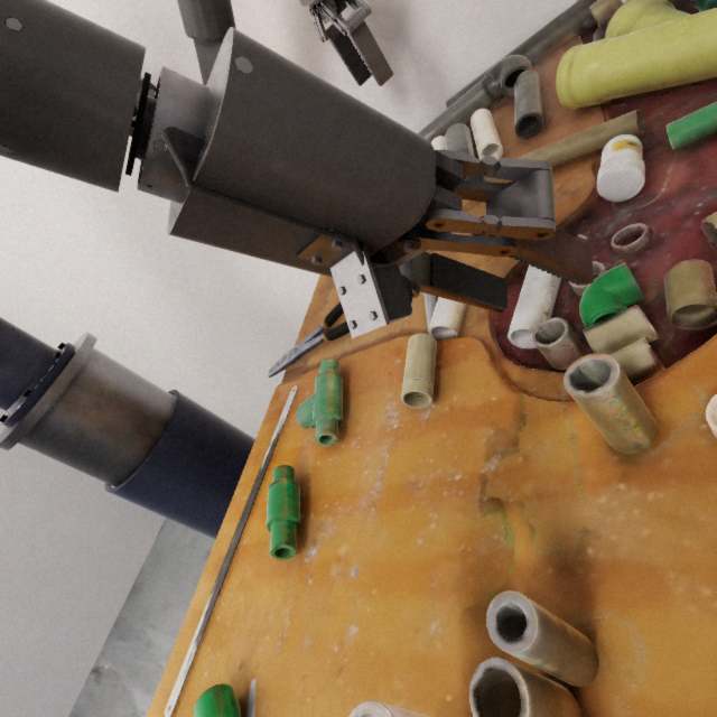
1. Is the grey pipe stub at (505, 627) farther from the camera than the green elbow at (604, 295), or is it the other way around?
the green elbow
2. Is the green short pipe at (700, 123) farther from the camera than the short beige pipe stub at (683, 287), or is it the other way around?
the green short pipe
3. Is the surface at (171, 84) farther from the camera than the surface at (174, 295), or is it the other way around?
the surface at (174, 295)
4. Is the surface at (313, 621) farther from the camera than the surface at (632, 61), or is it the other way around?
the surface at (632, 61)
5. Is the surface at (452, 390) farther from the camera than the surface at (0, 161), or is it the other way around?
the surface at (0, 161)
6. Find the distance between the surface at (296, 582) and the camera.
approx. 34.3 centimetres
